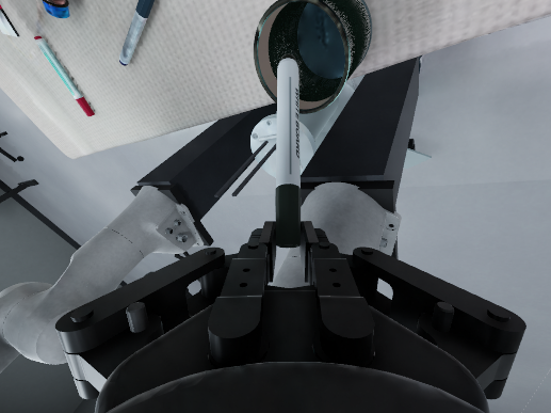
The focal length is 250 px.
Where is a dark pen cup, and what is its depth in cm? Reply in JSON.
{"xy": [335, 51], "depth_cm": 28.4}
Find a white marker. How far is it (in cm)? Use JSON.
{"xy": [285, 85], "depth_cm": 17.3}
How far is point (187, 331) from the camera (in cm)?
6.7
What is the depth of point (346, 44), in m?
0.195
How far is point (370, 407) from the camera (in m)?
0.022
